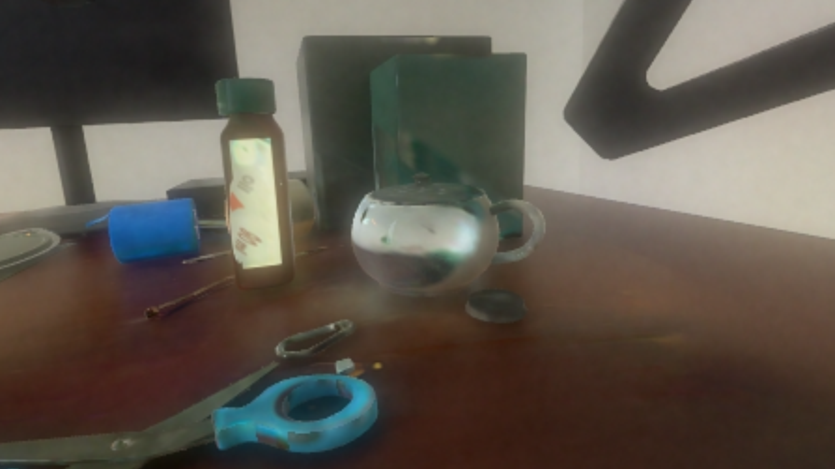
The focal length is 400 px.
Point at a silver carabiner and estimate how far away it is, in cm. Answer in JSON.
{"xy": [340, 324], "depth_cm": 19.9}
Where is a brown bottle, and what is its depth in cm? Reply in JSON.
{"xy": [245, 152], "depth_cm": 24.1}
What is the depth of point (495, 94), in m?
0.312
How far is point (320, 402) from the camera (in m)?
0.146
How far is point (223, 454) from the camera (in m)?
0.124
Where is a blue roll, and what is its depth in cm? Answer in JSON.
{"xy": [167, 225], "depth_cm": 32.7}
